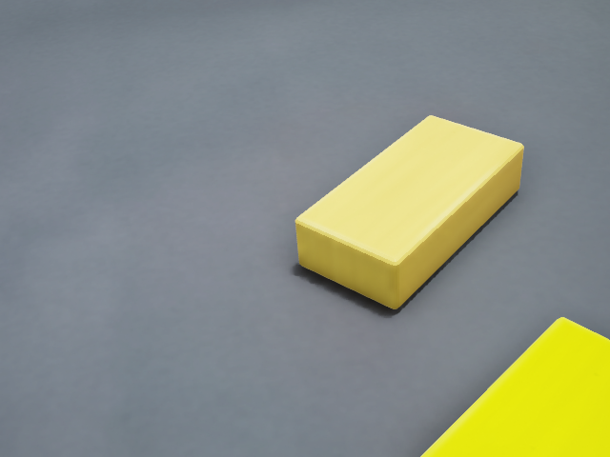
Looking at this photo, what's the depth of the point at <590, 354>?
156 millimetres.
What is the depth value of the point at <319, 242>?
196 millimetres.
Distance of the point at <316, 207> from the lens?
201 millimetres.
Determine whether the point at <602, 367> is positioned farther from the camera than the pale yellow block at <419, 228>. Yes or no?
No.
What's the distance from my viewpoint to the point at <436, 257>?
198 millimetres.
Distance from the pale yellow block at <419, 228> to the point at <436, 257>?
11 millimetres.
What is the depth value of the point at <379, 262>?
185 millimetres.
